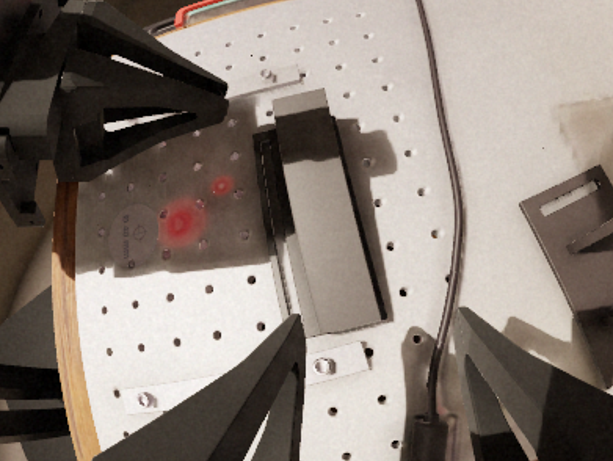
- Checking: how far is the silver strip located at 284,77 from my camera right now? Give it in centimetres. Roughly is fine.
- Around 23 cm.
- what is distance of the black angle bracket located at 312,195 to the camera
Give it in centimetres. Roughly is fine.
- Around 18 cm.
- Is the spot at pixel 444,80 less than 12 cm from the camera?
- No.
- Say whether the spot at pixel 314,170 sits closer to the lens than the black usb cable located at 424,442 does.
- No.
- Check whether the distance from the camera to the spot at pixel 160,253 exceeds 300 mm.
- No.
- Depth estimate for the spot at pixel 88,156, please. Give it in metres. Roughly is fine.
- Around 0.15 m.
